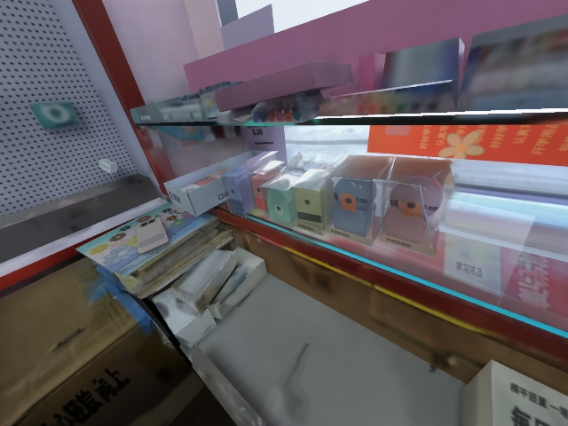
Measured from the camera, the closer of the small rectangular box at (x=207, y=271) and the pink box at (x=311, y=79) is the pink box.
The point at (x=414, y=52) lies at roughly 21.6 centimetres from the camera.
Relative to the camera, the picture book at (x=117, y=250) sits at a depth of 50.7 centimetres.
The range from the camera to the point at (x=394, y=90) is 18.7 centimetres.
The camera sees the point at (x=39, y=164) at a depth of 69.2 centimetres.
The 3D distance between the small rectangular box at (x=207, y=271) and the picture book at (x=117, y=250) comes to 23.2 centimetres.
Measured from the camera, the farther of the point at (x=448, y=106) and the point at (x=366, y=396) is the point at (x=366, y=396).
